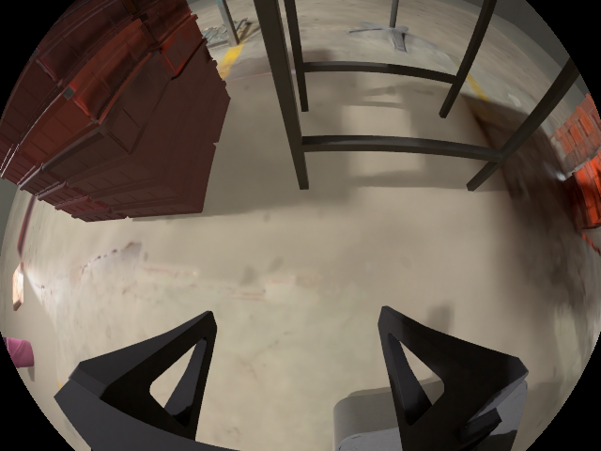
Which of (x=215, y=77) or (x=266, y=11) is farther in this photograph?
(x=215, y=77)

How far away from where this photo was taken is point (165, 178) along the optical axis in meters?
0.507

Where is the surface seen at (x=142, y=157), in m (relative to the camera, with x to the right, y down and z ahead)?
(-0.373, -0.161, 0.407)

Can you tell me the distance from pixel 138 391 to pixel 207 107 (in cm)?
89.6

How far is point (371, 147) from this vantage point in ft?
1.626

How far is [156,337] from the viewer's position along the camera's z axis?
2.53 inches

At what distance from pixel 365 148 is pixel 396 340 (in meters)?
0.491

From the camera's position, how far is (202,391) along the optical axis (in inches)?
3.07

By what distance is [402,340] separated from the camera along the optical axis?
0.252 feet

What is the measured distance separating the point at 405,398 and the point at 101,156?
0.662 metres

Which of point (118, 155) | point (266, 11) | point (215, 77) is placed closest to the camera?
point (266, 11)

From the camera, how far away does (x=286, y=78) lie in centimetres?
31.9

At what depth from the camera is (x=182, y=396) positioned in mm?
69

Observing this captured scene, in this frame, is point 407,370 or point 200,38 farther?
point 200,38

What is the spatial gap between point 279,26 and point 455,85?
0.789m

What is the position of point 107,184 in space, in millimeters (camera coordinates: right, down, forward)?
(-610, -129, 496)

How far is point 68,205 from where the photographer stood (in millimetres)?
567

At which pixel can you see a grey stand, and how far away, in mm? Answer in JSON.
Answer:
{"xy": [391, 35], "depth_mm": 989}
